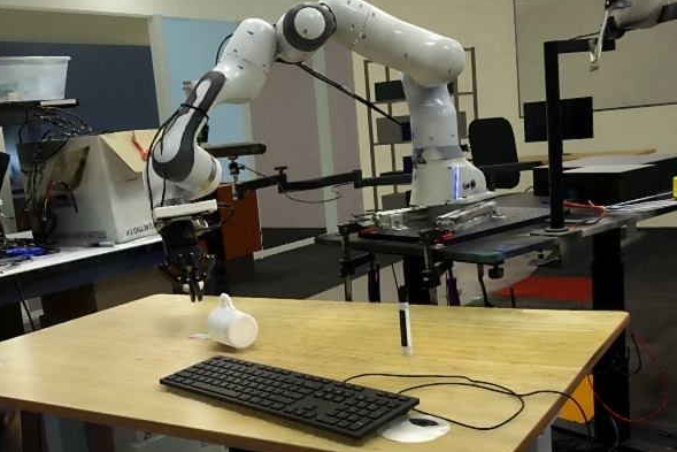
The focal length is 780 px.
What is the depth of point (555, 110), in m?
1.699
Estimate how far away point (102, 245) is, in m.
2.211
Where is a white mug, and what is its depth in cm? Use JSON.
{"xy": [231, 328], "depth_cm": 145.0}
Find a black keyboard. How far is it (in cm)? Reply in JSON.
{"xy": [320, 407], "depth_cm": 106.4}
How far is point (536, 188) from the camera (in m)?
2.435
